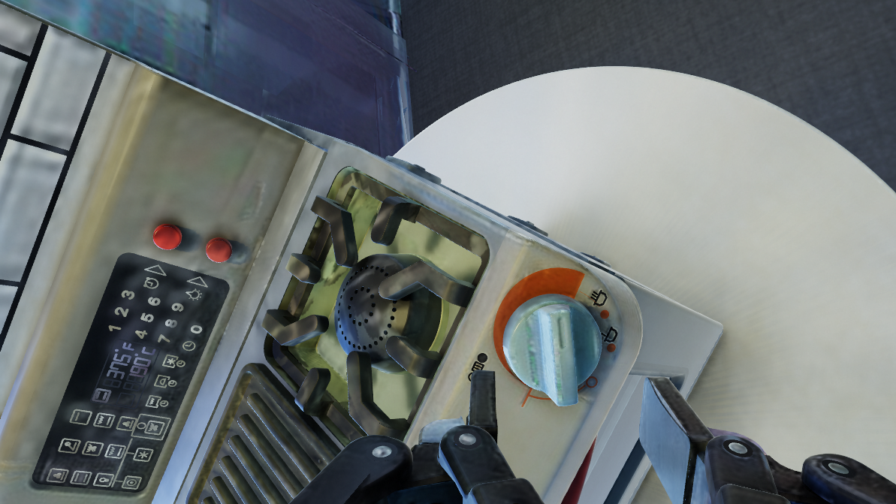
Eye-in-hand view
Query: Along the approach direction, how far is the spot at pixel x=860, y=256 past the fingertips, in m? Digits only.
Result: 0.298
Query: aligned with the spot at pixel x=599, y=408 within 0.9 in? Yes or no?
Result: no
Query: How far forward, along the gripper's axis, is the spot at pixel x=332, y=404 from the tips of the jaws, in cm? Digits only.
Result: 10.2
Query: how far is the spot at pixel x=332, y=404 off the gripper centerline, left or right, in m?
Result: 0.105 to the left
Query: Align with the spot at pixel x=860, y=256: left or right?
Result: right
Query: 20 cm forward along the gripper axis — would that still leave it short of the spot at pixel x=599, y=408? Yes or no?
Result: no
